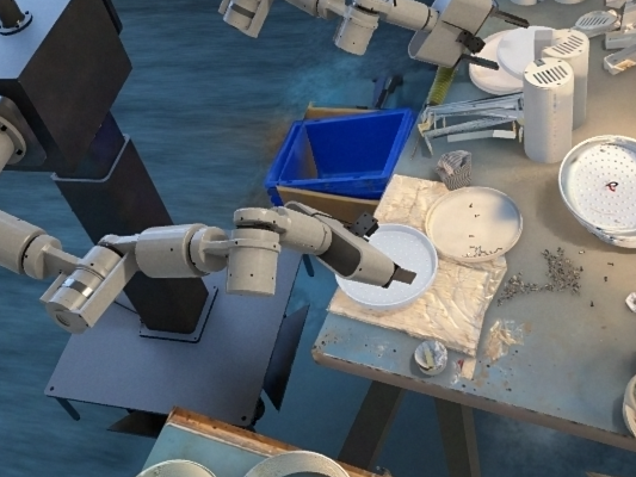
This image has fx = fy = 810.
Query: Depth of point (621, 181) from the viewer?
[a] 1.39 m [b] 2.02 m
Result: [a] 1.39 m
Query: Could you tell me how far apart point (588, 16) and point (1, 123) really are?
[a] 1.19 m [b] 1.97 m
Result: [a] 1.19 m
Query: Point (74, 88) is less than 4 m from camera, true?
[a] Yes [b] No
Result: [a] Yes
Query: Work out which of point (1, 123) and point (588, 16) is closer to the camera.
[a] point (588, 16) [b] point (1, 123)
Result: [b] point (1, 123)
Query: Estimate depth: point (432, 271).
[a] 2.88 m [b] 1.40 m
Result: [b] 1.40 m
Query: camera to point (350, 110) distance pls
[a] 9.58 m [b] 1.30 m [c] 4.93 m [d] 2.53 m
Result: [d] 2.53 m
